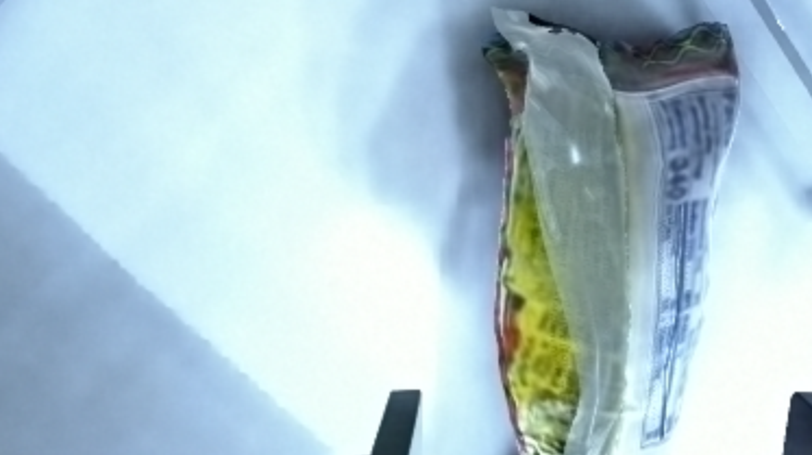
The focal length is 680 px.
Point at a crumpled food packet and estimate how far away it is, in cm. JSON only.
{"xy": [573, 138], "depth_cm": 15.7}
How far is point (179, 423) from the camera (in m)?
0.22
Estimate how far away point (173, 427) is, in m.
0.22
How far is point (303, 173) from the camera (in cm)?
19.1
